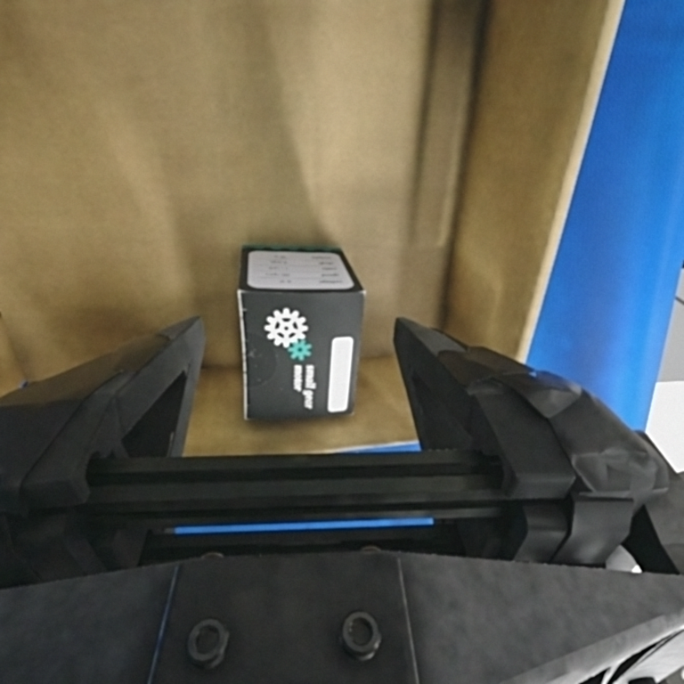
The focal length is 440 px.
Question: Estimate depth: the point at (275, 253).
Answer: 19.3 cm

Question: Measured from the camera, is the black box at pixel (280, 284) farther than the point at (598, 606)? Answer yes or no.
Answer: yes

Question: Depth to the point at (404, 454), please.
Answer: 9.2 cm

Question: 4.6 cm: is the point at (607, 553) farther than that from the camera? Answer yes or no.
Answer: yes

Question: Given the point at (674, 150) and the point at (306, 158), return the one closer to the camera.
Answer: the point at (306, 158)

